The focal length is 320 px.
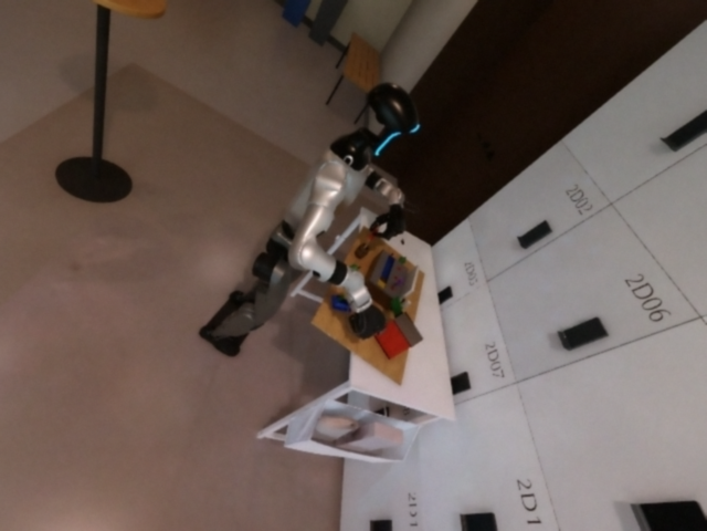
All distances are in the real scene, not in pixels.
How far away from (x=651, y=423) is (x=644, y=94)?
3.045 feet

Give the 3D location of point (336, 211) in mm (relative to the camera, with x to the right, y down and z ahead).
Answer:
(-48, -149, 896)

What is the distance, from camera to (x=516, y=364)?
96.5 centimetres

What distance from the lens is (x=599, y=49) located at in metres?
1.816

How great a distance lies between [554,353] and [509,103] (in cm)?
210.8

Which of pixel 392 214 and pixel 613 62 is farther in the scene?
pixel 613 62

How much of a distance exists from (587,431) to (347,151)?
2.892 ft

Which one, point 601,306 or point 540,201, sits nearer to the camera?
point 601,306

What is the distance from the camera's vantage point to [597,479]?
0.698m

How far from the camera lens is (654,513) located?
59.9 centimetres

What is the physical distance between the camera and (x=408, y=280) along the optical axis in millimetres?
1137

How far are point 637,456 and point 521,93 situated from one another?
2.339m

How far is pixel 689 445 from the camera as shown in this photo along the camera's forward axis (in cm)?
60.4

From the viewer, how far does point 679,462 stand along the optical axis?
605 mm

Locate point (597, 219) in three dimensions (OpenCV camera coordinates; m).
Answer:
(0.708, -0.133, 0.934)

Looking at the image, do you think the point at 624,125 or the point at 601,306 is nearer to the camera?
the point at 601,306

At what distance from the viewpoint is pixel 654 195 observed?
0.830 meters

